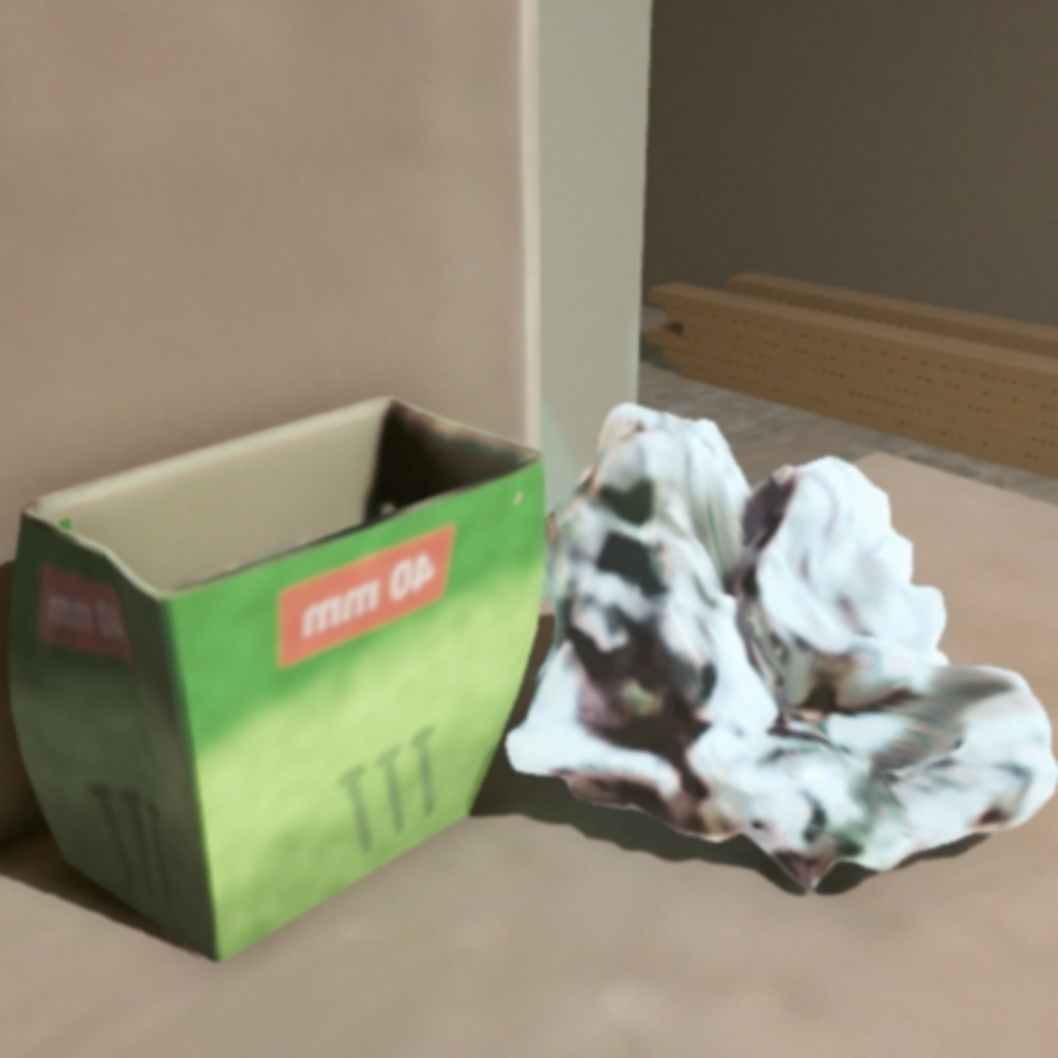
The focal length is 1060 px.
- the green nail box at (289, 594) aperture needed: 9.7 cm
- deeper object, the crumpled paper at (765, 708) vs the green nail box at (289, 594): The crumpled paper
